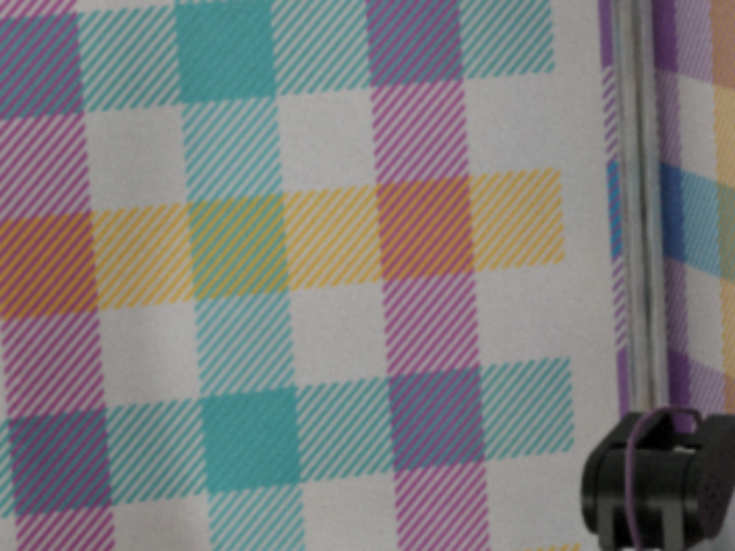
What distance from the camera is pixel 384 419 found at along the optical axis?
12.246ft

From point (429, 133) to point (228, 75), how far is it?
19.5 cm

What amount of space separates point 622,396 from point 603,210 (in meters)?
0.175

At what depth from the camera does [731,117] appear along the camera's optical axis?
3.589 meters

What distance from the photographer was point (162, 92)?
3636mm

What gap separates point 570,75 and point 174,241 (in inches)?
15.64

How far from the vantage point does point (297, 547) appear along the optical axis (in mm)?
3723

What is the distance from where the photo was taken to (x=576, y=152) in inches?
147.91

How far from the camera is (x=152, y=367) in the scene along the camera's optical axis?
3.663 meters

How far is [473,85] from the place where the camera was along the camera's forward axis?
12.205 ft

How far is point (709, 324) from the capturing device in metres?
3.693

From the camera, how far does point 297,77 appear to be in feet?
12.043

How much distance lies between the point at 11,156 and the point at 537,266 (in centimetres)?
50.0

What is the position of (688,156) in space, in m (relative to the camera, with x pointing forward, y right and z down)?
(3.701, 0.289, -0.107)

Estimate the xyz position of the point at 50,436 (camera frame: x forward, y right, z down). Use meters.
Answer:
(3.643, -0.280, 0.142)

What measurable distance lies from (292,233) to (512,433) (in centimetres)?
28.4

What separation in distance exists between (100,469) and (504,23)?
1.778 feet

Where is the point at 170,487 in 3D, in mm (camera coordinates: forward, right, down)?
(3681, -176, 190)
